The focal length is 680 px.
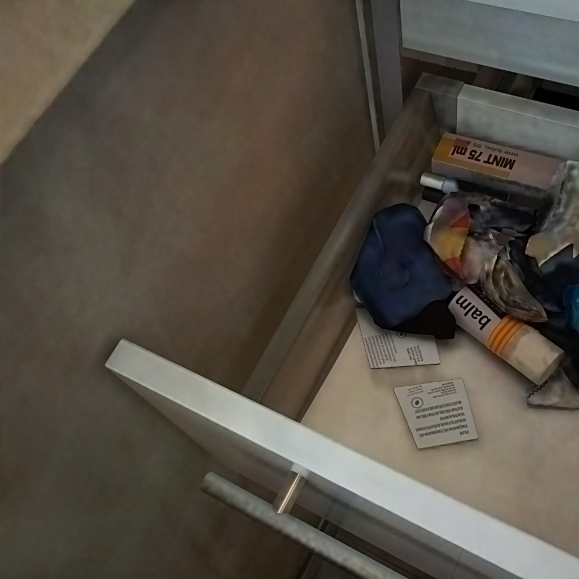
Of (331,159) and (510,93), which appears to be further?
(510,93)

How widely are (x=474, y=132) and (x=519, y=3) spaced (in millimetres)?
174

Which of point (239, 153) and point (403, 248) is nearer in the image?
point (239, 153)

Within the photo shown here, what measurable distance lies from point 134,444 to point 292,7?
30.2 centimetres

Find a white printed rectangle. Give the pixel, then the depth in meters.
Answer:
(450, 422), 0.507 meters

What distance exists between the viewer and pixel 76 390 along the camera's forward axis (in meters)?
0.375

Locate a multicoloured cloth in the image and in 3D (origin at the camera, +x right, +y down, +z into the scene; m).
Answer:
(463, 253), at (0.136, -0.029, 0.530)

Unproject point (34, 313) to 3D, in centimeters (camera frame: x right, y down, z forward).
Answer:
(-12.2, 1.2, 32.5)

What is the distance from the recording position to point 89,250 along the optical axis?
343 millimetres

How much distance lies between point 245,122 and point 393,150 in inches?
6.61

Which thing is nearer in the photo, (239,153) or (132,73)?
(132,73)

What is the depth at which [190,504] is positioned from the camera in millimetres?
568

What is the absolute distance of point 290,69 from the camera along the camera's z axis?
0.458 meters

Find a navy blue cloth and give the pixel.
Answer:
(395, 240)

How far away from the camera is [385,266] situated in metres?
0.538

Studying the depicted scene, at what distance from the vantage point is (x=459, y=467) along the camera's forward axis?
0.493 metres

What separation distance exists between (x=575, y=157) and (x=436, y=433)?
257 mm

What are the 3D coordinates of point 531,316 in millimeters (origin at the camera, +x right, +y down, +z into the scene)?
(181, 20, 507)

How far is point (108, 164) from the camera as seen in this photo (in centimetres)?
33.3

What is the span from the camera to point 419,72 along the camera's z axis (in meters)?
0.609
